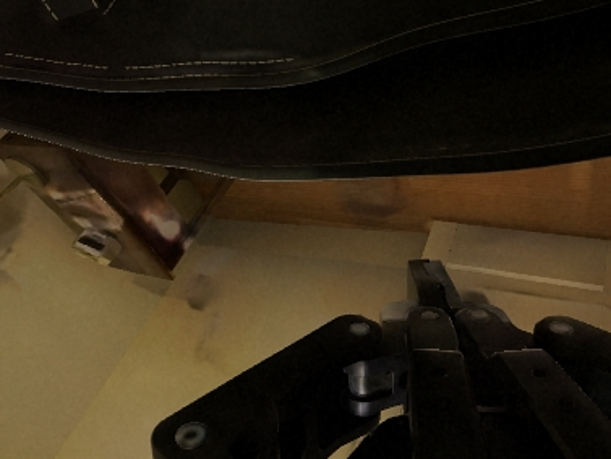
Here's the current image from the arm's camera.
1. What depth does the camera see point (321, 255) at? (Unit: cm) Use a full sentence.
The camera is separated from point (321, 255) by 211.9 centimetres.
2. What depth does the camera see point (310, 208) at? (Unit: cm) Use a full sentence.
The camera is separated from point (310, 208) by 216.4 centimetres.
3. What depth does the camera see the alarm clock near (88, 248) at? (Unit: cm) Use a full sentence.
The camera is separated from the alarm clock near (88, 248) by 162.1 centimetres.
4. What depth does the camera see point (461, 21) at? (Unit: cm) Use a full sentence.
The camera is separated from point (461, 21) by 16.0 centimetres.
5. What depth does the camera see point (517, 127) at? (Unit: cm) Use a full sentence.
The camera is separated from point (517, 127) by 14.8 centimetres.
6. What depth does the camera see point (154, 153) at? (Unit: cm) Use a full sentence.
The camera is separated from point (154, 153) by 23.1 centimetres.
